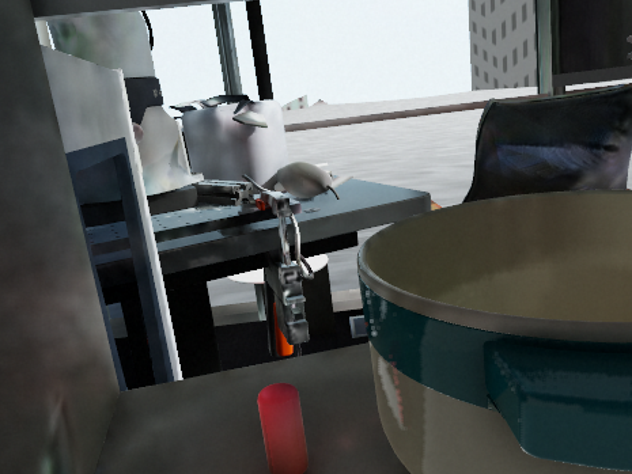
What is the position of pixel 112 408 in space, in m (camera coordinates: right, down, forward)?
(-0.077, 0.065, 0.221)

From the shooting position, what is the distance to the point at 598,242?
8.29 inches

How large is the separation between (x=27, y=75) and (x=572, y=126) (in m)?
1.957

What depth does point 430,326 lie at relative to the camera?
123 mm

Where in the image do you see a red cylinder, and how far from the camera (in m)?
(287,431), 0.163 m

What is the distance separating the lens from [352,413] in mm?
199

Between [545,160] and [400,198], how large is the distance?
1399 mm

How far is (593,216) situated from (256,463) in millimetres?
145

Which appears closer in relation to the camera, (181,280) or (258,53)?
(181,280)

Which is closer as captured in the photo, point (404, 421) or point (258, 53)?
point (404, 421)

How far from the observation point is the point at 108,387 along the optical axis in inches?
8.68

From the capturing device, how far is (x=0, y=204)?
0.146m

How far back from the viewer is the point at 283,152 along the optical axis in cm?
80.8

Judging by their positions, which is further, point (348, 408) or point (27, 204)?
point (348, 408)

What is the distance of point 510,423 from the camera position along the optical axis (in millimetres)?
101

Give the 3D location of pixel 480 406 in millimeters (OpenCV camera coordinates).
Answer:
(34, 35, 119)

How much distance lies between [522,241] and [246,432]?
12.2 centimetres

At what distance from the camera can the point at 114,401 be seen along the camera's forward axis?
22.7 cm
